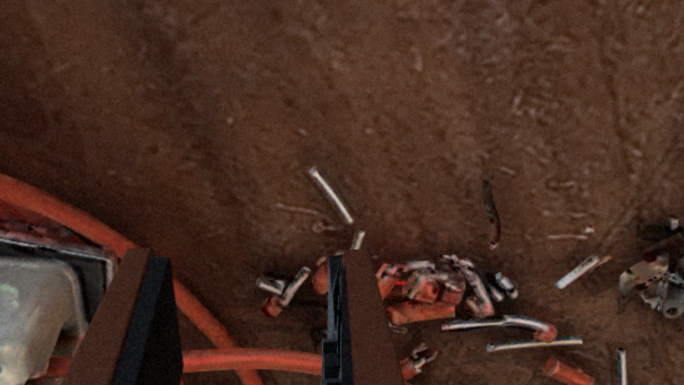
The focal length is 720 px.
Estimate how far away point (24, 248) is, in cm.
25.5
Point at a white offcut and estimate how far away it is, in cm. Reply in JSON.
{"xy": [332, 195], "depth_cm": 25.0}
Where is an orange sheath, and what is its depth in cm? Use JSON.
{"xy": [577, 381], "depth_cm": 28.9}
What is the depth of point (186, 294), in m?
0.281
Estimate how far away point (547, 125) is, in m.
0.228
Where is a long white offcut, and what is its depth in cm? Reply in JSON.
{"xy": [573, 340], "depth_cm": 28.1}
